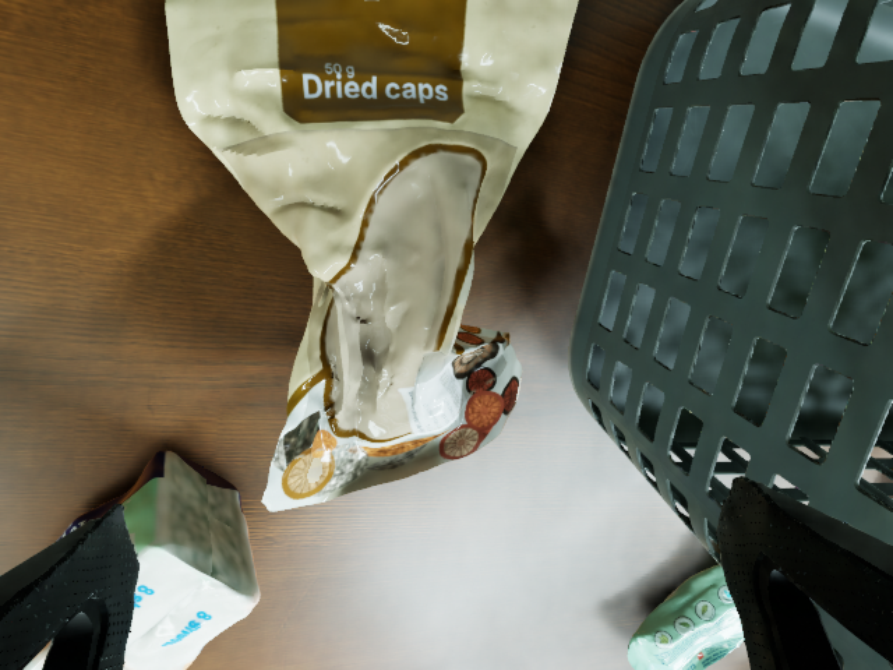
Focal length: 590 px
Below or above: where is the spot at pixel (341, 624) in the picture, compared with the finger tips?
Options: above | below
below
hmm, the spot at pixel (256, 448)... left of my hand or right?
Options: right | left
left
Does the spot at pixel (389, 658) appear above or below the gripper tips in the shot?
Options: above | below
below
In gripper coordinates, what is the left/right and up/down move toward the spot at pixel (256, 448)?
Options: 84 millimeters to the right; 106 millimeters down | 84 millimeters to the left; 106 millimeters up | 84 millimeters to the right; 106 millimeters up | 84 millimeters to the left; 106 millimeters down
84 millimeters to the left; 106 millimeters down
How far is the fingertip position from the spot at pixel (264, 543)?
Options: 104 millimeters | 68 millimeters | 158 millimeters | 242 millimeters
242 millimeters
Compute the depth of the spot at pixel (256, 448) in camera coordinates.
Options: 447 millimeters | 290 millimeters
290 millimeters
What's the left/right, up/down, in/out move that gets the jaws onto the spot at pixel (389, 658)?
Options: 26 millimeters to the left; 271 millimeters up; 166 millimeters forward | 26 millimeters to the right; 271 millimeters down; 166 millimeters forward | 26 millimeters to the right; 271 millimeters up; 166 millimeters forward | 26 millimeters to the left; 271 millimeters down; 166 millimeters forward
26 millimeters to the left; 271 millimeters down; 166 millimeters forward
